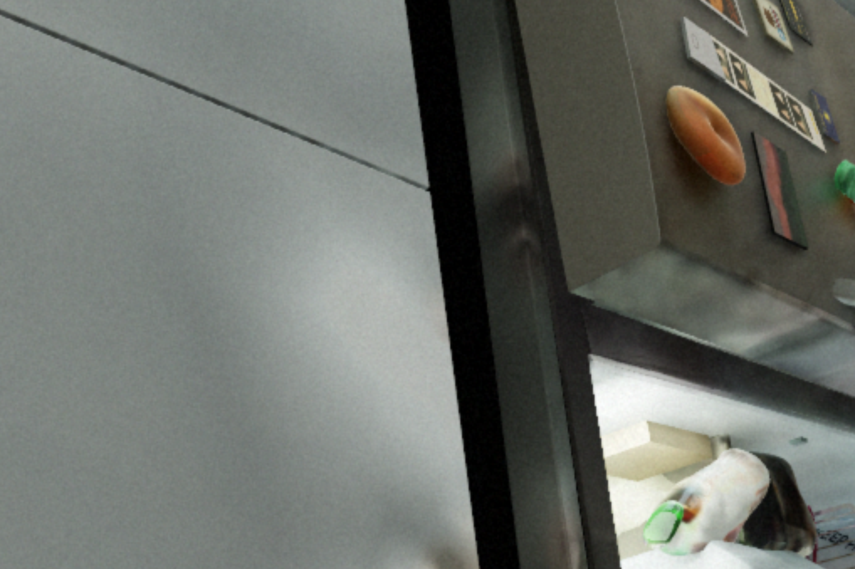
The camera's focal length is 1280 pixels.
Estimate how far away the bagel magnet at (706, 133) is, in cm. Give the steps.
Physical size: about 9.6 cm
Opposite edges: (670, 89), (742, 178)
Size in the image = sqrt((742 - 670)^2 + (178 - 89)^2) = 114 px
Distance from the camera = focal length * physical size / size in the image = 1280 * 9.6 / 114 = 107.8 cm
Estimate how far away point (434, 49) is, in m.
1.238
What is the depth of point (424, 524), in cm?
89.7
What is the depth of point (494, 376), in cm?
110.3
